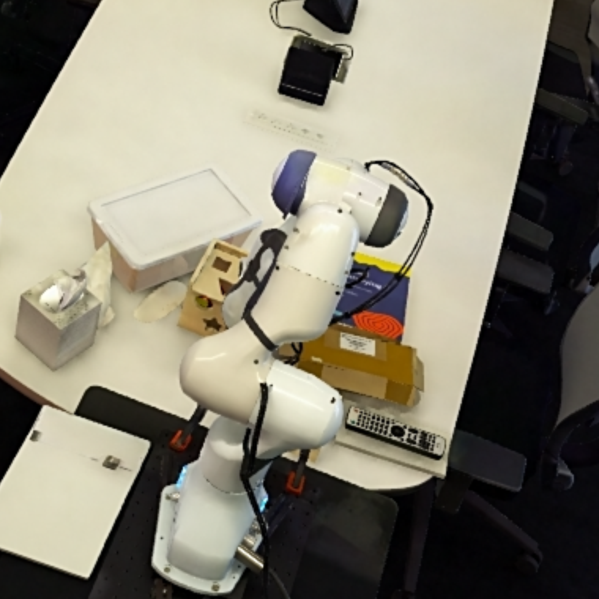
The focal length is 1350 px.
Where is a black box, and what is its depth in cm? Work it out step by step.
Position in the image: (295, 81)
Endpoints: (283, 69), (330, 83)
Apparent span = √((330 - 283)² + (83 - 69)²) = 49 px
Real span ≈ 12.3 cm
Depth = focal length × real span / apparent span = 1350 × 12.3 / 49 = 338.9 cm
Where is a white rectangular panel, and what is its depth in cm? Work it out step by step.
Position in the image: (38, 497)
Endpoints: (9, 466), (116, 516)
Apparent span = √((116 - 9)² + (516 - 466)²) = 118 px
Real span ≈ 20.0 cm
Depth = focal length × real span / apparent span = 1350 × 20.0 / 118 = 228.8 cm
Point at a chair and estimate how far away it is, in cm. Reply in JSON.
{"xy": [62, 8], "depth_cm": 389.1}
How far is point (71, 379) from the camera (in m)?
2.625
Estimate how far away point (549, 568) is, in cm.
349.8
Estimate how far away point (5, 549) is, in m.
2.161
